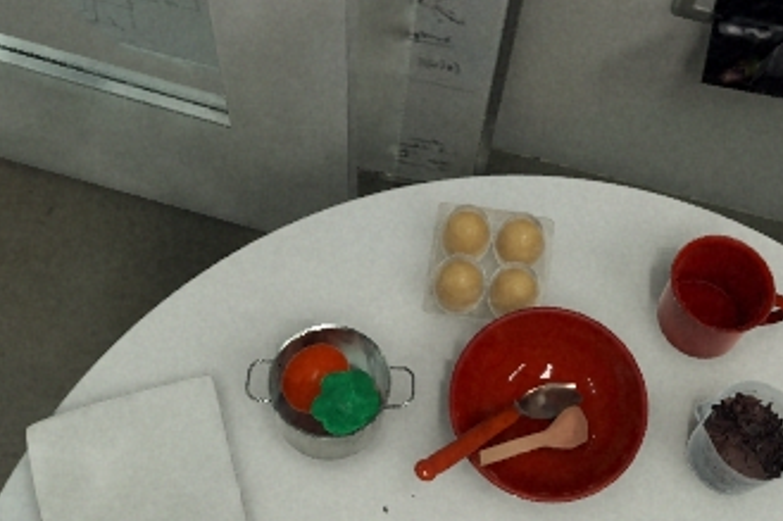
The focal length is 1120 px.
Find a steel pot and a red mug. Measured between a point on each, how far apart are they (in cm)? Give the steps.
Steel pot: pixel (308, 443), depth ≈ 87.5 cm
Red mug: pixel (696, 324), depth ≈ 93.6 cm
Offset across the image ≈ 32.3 cm
Depth offset = 93.6 − 87.5 = 6.1 cm
Straight-line distance = √(offset across the image² + depth offset²) = √(32.3² + 6.1²) = 32.9 cm
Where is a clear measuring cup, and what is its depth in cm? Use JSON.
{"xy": [729, 484], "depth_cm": 89.5}
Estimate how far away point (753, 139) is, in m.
1.614
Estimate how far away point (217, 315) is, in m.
0.957
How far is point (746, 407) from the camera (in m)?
0.911
